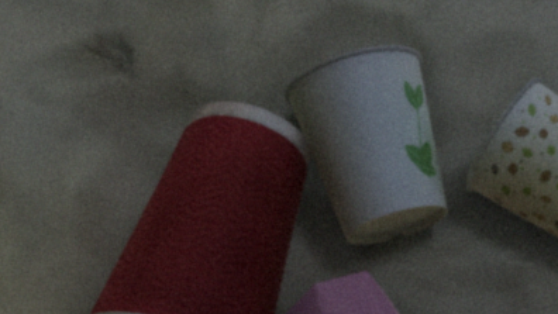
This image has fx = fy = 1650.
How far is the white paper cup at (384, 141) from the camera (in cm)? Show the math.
True size ≈ 6.0 cm
Opposite edges: (314, 160), (431, 129)
Size in the image = √((431 − 314)² + (160 − 129)²) = 121 px
Depth = focal length × true size ÷ size in the image = 1650 × 6.0 ÷ 121 = 81.8 cm
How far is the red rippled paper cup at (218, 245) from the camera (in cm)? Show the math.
True size ≈ 7.3 cm
Opposite edges: (136, 224), (285, 263)
Size in the image = √((285 − 136)² + (263 − 224)²) = 154 px
Depth = focal length × true size ÷ size in the image = 1650 × 7.3 ÷ 154 = 78.2 cm
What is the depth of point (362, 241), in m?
0.838
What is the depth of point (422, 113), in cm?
81.6
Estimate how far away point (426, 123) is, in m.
0.818
